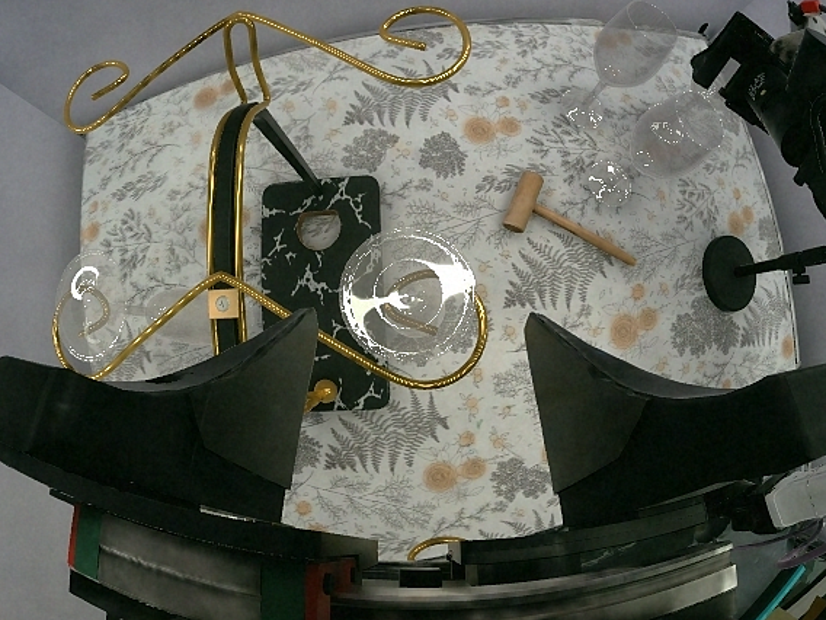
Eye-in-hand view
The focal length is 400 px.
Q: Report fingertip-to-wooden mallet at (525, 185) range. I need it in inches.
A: 13.6in
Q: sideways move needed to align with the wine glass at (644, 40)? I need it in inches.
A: Right by 8.3in
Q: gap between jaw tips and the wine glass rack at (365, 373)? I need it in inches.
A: 11.8in
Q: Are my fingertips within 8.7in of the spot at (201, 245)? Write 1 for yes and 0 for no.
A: 0
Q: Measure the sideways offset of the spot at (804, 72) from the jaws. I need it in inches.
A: Right by 12.0in
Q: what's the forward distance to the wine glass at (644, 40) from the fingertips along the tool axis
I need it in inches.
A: 11.3in
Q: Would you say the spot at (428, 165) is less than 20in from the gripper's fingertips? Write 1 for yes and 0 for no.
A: 1
